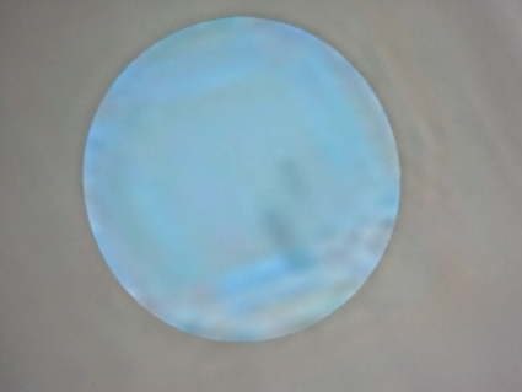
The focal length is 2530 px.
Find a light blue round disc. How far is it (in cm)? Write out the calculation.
Position in the image: (248, 180)
Endpoints: (169, 34), (314, 324)
Size in pixels = √((314 − 169)² + (324 − 34)²) = 324 px
Physical size ≈ 7.8 cm
Depth = focal length × physical size / size in pixels = 2530 × 7.8 / 324 = 60.9 cm
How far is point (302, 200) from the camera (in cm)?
60.2
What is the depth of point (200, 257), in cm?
60.0
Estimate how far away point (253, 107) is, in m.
0.60
